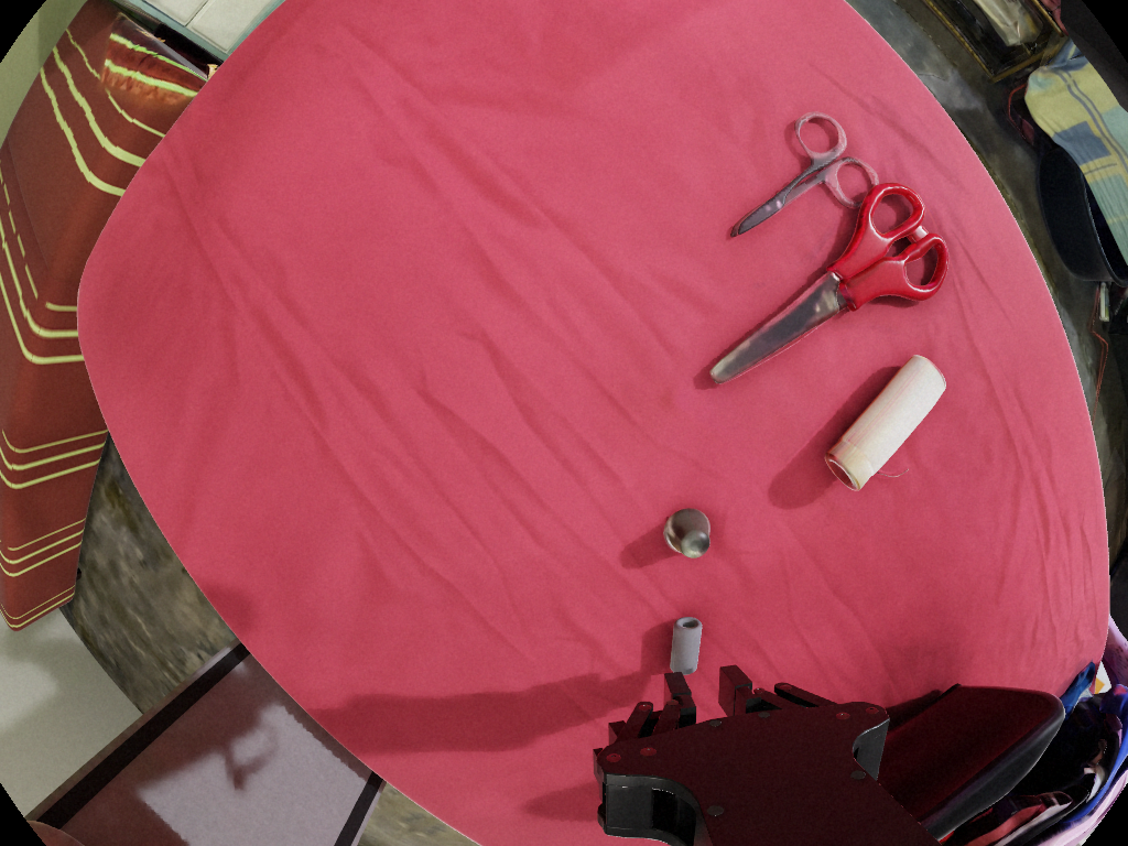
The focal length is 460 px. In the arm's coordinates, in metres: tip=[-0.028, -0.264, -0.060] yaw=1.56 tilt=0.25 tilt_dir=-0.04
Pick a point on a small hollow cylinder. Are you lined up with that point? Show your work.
Small hollow cylinder: at (687, 664)
Going straight down, the gripper lands at: (694, 667)
Gap right in the picture ≈ -0.003 m
Gap up in the picture ≈ 0.003 m
Picture right, in the arm's axes = (cos(yaw), sin(yaw)) = (cos(1.56), sin(1.56)) = (0.011, 1.000)
Picture up, in the arm's axes = (-sin(yaw), cos(yaw)) = (-1.000, 0.011)
Move = gap right × picture right + gap up × picture up = -0.003 × (0.011, 1.000) + 0.003 × (-1.000, 0.011) = (-0.003, -0.003) m
Target = tip + move = (-0.028, -0.264) + (-0.003, -0.003) = (-0.031, -0.267) m
Distance to move = √((-0.003)² + (-0.003)²) = 0.004 m
Lined up (within 0.02 m)? 0.004 < 0.02, so yes
